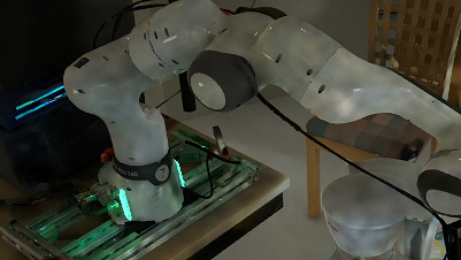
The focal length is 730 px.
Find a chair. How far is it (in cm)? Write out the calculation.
Pixel: (374, 21)
Edges: (369, 32), (456, 50)
Span in pixels = sqrt((456 - 369)**2 + (50 - 32)**2) = 89 px
Physical span ~ 35.3 cm
Distance = focal length * physical span / span in pixels = 730 * 35.3 / 89 = 289.5 cm
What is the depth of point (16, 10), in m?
1.511
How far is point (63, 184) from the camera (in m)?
1.691
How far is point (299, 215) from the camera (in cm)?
294.4
